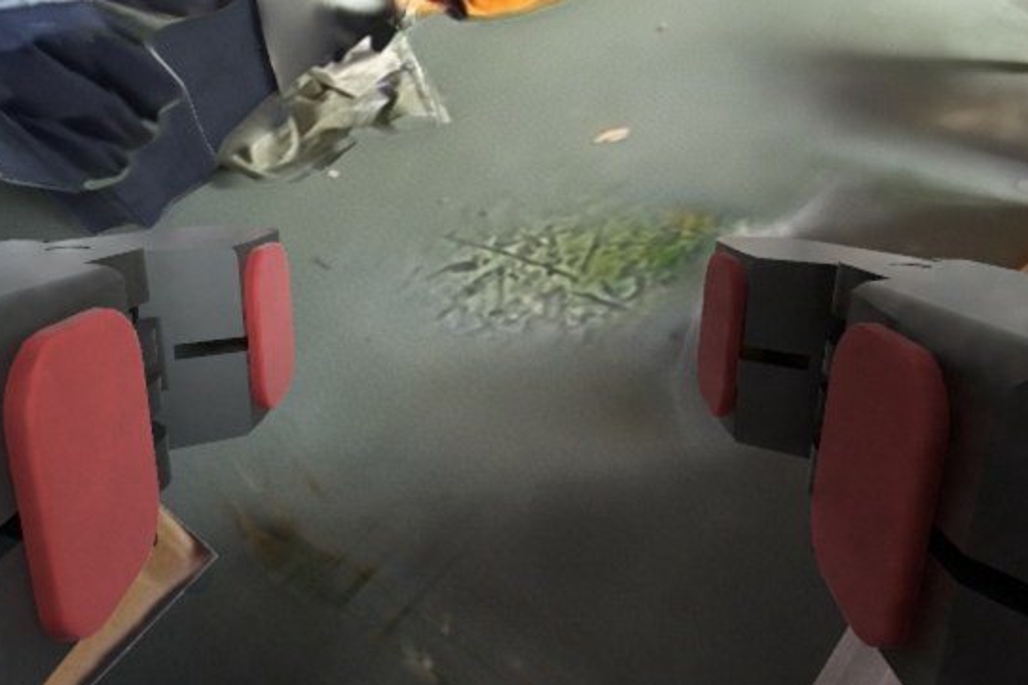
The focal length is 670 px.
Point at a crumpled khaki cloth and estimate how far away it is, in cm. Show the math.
Position in the image: (367, 69)
Edges: (224, 139), (422, 69)
Size in the image = √((422 - 224)² + (139 - 69)²) = 210 px
True size ≈ 29.8 cm
Depth = focal length × true size / size in the image = 670 × 29.8 / 210 = 95.1 cm
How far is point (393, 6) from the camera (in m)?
0.99
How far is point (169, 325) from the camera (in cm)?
12.2
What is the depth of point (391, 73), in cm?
96.3
